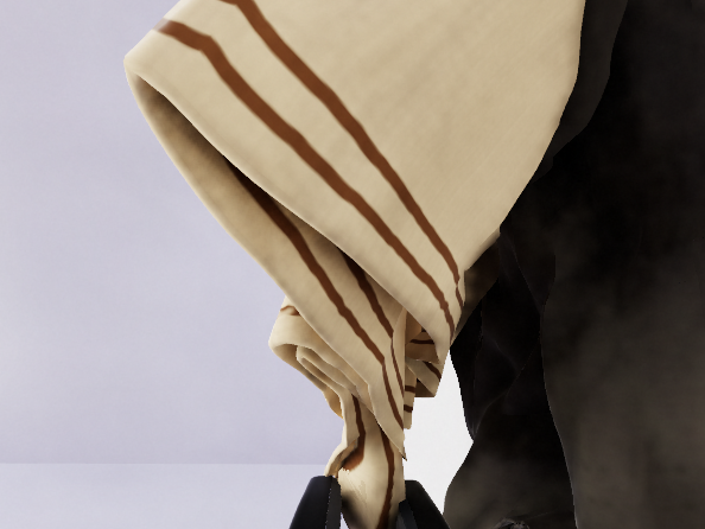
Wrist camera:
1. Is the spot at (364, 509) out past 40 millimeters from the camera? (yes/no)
yes
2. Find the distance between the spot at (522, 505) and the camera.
~94 millimeters
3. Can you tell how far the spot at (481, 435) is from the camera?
~105 millimeters
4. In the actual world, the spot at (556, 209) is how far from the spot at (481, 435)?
~60 millimeters
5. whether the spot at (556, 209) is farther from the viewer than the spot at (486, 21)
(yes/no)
yes
